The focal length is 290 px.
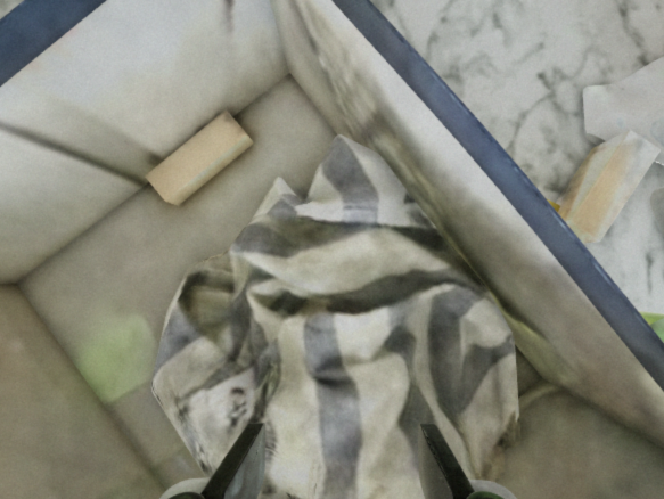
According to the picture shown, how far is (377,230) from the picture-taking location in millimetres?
146

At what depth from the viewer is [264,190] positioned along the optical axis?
0.223 m

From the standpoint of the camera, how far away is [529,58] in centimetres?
21.7

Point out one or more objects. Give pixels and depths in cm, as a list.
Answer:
- wooden block (224, 148): 21.2 cm

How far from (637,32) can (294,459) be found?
1.265 feet

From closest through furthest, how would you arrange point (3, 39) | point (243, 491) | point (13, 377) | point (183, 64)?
1. point (243, 491)
2. point (3, 39)
3. point (183, 64)
4. point (13, 377)

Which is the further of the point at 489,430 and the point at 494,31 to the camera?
the point at 494,31

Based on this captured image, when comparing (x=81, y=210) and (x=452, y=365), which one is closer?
(x=452, y=365)

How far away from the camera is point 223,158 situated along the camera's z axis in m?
0.217

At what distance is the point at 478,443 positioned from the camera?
168 millimetres

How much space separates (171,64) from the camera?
0.166 meters

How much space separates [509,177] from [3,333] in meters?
0.308

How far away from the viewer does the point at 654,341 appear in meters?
0.084

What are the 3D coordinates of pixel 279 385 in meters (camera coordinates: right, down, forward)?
(-0.026, 0.071, 0.150)

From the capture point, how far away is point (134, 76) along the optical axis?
0.159 meters

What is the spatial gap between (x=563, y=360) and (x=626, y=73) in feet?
0.763

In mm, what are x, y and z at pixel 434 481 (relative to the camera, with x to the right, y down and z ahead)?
(32, 71, 84)

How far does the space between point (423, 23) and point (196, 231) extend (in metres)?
0.242
